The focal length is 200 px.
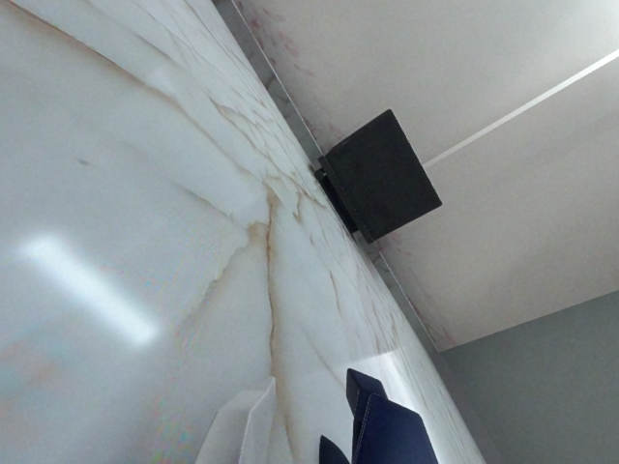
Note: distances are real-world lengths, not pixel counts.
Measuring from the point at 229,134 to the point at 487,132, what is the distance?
162.9 centimetres

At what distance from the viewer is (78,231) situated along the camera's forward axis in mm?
81

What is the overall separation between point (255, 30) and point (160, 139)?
59.90 inches

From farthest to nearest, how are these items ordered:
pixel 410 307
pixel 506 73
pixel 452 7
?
1. pixel 410 307
2. pixel 506 73
3. pixel 452 7

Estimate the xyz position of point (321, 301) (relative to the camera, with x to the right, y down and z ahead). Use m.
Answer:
(0.016, 0.092, 0.268)

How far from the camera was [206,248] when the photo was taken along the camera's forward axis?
137 millimetres

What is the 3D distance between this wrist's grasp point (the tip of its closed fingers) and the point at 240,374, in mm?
52

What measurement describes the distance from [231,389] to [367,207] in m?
1.044

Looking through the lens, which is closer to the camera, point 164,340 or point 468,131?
point 164,340

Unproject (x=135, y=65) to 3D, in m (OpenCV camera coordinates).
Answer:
(-0.151, -0.145, 0.175)

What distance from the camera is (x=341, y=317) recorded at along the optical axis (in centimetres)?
30.6

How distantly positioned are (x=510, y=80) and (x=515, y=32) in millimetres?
231

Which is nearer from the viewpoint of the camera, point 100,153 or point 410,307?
point 100,153

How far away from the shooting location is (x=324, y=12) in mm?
1130

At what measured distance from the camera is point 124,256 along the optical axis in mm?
91

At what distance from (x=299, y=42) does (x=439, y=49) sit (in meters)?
0.822

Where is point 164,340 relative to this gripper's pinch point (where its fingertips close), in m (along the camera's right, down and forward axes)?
(-0.065, -0.015, 0.006)

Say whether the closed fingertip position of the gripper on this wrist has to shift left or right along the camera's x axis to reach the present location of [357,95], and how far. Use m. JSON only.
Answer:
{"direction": "right", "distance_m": 0.303}

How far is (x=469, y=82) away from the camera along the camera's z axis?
48.26 inches

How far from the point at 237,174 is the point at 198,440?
0.742 feet

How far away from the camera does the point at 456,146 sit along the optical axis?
1.339 m

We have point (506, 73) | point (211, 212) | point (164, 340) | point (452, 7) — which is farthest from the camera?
point (506, 73)

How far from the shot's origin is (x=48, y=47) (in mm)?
111

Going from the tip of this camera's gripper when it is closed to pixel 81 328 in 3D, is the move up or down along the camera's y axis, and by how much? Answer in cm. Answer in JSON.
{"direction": "up", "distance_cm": 3.0}

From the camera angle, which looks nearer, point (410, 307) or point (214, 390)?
point (214, 390)

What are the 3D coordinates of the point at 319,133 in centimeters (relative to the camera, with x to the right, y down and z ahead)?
(6.9, -67.1, 137.5)

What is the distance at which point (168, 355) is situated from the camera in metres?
0.086
